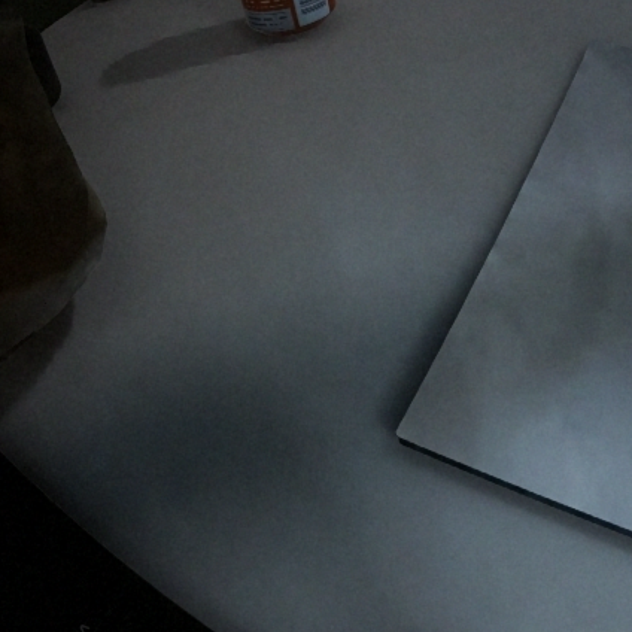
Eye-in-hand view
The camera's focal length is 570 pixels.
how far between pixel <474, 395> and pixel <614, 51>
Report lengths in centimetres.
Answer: Roughly 25 centimetres.
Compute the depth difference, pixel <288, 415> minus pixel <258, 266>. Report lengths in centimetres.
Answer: Estimated -4 centimetres.
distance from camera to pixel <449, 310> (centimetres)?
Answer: Roughly 21 centimetres from the viewpoint.
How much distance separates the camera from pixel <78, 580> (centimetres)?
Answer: Estimated at 16 centimetres.
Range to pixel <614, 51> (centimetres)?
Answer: It's about 28 centimetres away.
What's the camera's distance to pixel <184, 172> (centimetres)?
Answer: Its depth is about 29 centimetres.
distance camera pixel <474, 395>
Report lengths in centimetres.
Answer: The depth is 18 centimetres.
